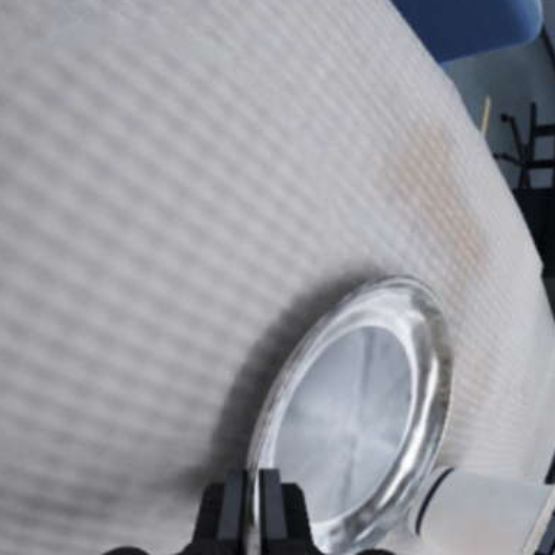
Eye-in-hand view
(1) Say how far the tool tip is from the white paper cup located at (505, 529). No need to be exact.
Solution: 0.16 metres
